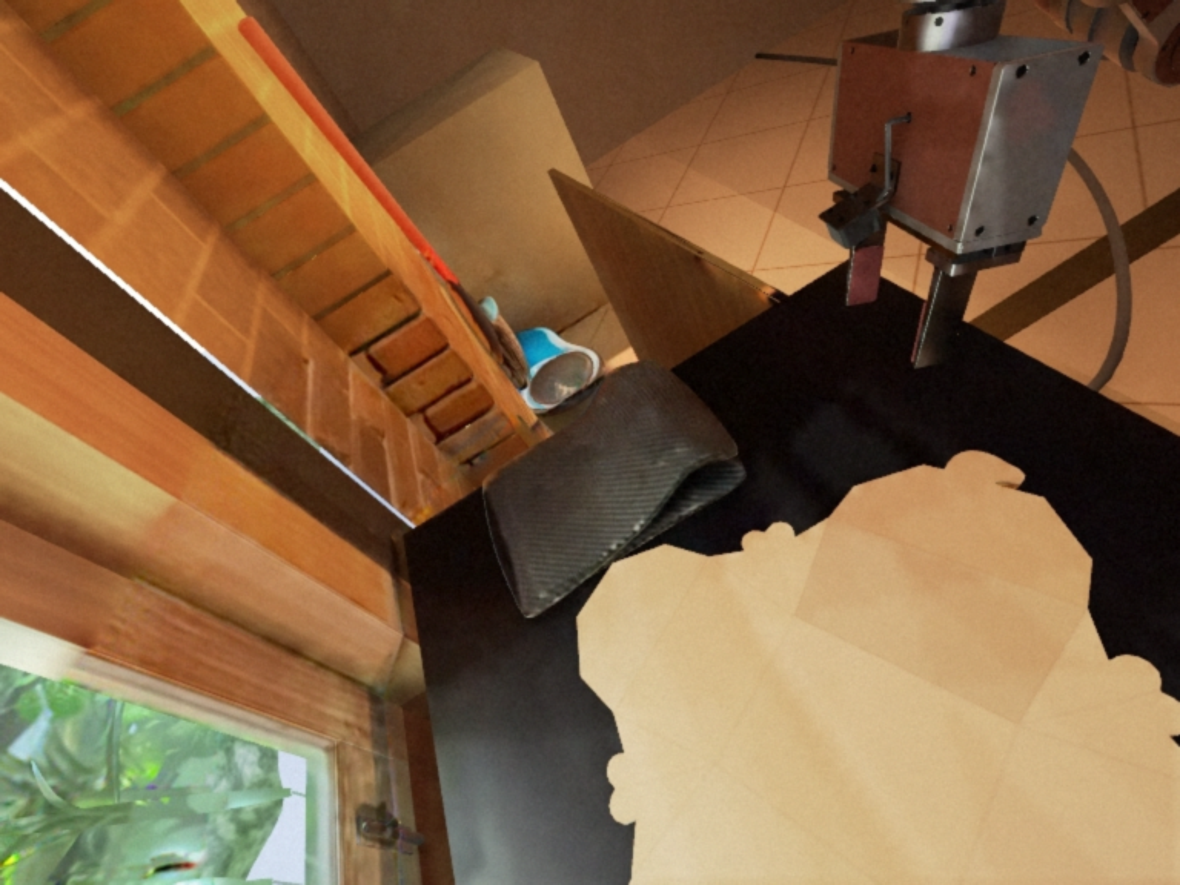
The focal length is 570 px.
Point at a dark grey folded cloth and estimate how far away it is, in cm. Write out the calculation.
Pixel: (672, 444)
Endpoints: (493, 544), (708, 407)
Size in pixels = sqrt((708 - 493)^2 + (544 - 407)^2) = 255 px
True size: about 23.2 cm
Depth = focal length * true size / size in pixels = 570 * 23.2 / 255 = 51.9 cm
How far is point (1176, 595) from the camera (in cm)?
31.6
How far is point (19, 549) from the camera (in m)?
0.354
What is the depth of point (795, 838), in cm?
28.7
